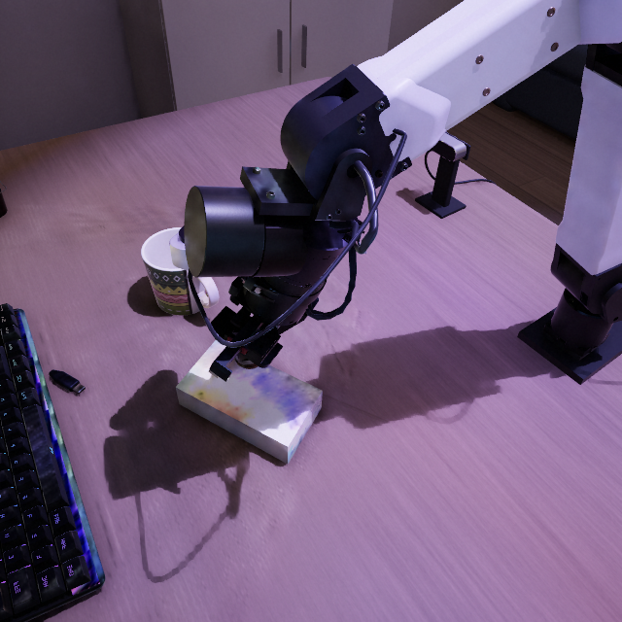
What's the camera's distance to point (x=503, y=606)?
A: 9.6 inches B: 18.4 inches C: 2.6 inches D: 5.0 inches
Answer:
B: 18.4 inches
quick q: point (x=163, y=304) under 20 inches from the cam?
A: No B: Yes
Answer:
A: No
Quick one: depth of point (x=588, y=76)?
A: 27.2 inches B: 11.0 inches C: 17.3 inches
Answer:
C: 17.3 inches
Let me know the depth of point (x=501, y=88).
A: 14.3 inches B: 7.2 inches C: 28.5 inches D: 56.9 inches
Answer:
A: 14.3 inches
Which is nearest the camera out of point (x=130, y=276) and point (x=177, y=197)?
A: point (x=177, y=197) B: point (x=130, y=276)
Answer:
B: point (x=130, y=276)
